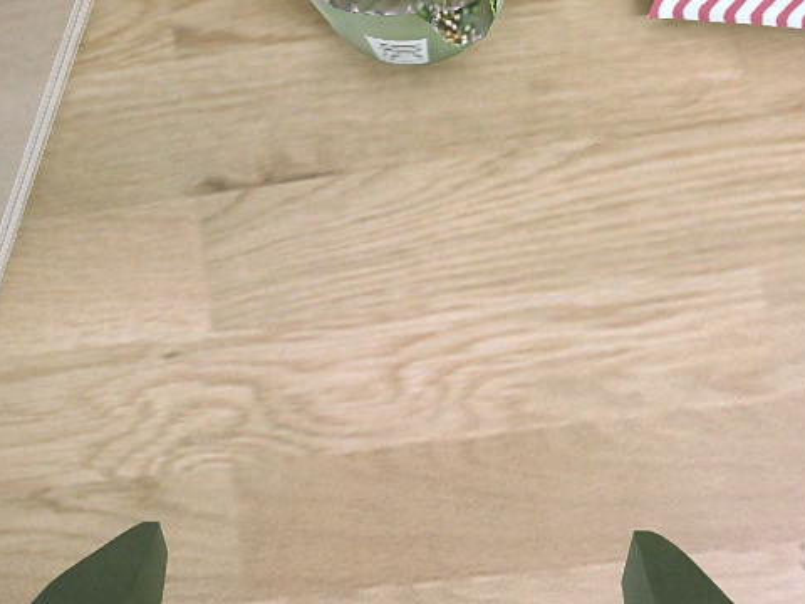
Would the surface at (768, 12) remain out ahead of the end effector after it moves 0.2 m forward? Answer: no
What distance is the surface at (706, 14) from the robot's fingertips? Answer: ~0.219 m
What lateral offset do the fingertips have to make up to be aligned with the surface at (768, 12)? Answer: right: 0.126 m
